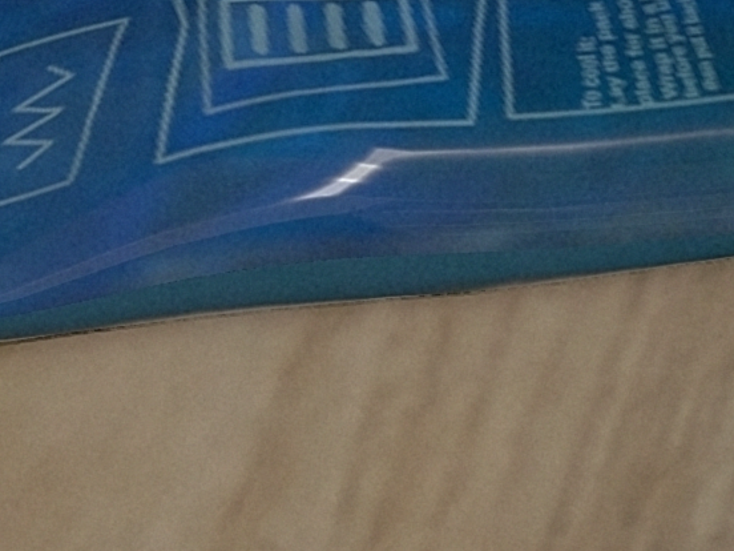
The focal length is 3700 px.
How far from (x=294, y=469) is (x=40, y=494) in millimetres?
27

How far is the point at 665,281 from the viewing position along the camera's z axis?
0.415 metres

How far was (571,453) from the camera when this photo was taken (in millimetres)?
396

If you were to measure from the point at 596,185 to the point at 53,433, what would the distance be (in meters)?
0.066

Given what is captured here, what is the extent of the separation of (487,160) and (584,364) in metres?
0.025

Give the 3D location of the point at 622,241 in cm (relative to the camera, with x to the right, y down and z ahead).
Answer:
(2.9, -0.4, 41.2)

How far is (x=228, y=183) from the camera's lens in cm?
40.5

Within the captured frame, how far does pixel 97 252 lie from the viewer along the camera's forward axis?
1.324ft

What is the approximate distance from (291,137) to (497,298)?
30 mm

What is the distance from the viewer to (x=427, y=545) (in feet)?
1.269

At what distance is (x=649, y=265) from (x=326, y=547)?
5.5 centimetres

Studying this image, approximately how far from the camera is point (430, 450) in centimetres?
39.7

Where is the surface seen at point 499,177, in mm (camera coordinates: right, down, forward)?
(15, -11, 408)

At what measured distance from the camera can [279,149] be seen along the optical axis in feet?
1.331

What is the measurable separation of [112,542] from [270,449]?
0.021m

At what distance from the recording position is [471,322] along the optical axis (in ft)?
1.346

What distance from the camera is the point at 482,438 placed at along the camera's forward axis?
398 mm

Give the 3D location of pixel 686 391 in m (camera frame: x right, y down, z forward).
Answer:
(0.035, 0.013, 0.403)
